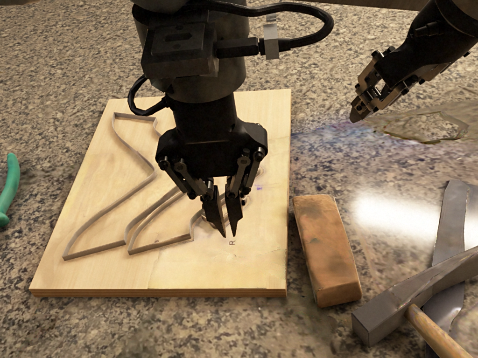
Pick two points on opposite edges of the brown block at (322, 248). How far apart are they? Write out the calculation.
Real span ≈ 4.6 cm
Edges: (303, 253), (349, 242)
Span in pixels = √((349 − 303)² + (253 − 242)²) = 47 px
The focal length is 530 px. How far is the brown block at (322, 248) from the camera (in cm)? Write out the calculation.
Depth = focal length × real span ÷ span in pixels = 530 × 4.6 ÷ 47 = 51.9 cm
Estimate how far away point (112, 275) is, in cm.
54.8
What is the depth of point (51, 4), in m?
1.081
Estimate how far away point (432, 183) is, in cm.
60.1
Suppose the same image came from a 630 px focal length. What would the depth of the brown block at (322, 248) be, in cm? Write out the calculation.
Depth = focal length × real span ÷ span in pixels = 630 × 4.6 ÷ 47 = 61.7 cm
